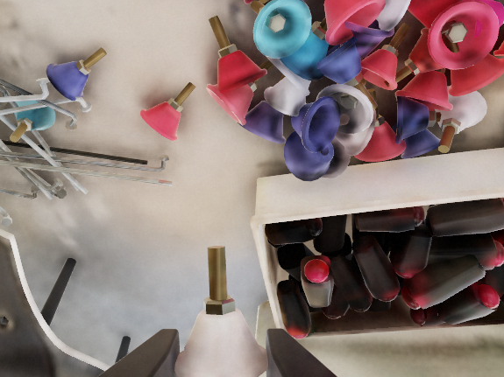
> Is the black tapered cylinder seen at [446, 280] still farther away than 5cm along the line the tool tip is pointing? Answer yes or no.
Yes.
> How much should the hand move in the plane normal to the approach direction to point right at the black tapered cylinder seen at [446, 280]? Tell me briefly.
Move 10.2cm right and 4.6cm down.
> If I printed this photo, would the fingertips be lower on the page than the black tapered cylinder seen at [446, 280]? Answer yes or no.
Yes.
